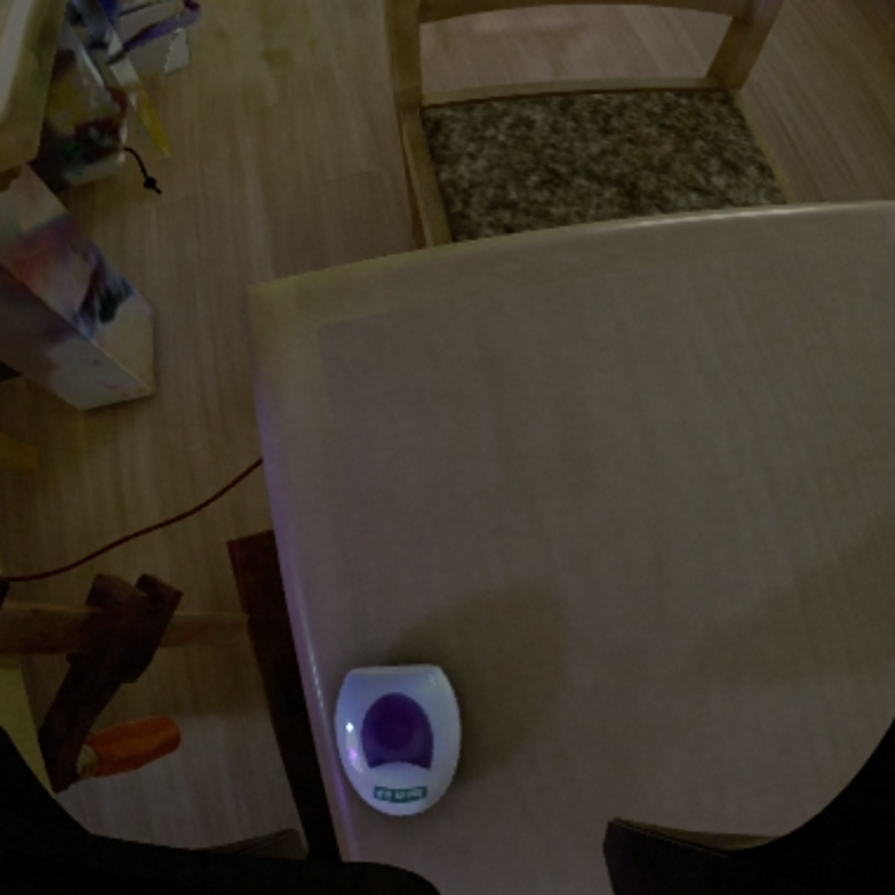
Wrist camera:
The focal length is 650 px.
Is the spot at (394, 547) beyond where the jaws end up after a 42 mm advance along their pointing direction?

Yep

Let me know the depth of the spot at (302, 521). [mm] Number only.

226

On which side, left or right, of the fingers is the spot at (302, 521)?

left

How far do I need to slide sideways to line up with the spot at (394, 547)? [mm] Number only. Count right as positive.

-19

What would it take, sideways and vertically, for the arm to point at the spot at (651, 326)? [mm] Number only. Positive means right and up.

[78, 109]

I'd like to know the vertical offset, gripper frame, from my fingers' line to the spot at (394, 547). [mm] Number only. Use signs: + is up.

35

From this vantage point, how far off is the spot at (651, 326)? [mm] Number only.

237

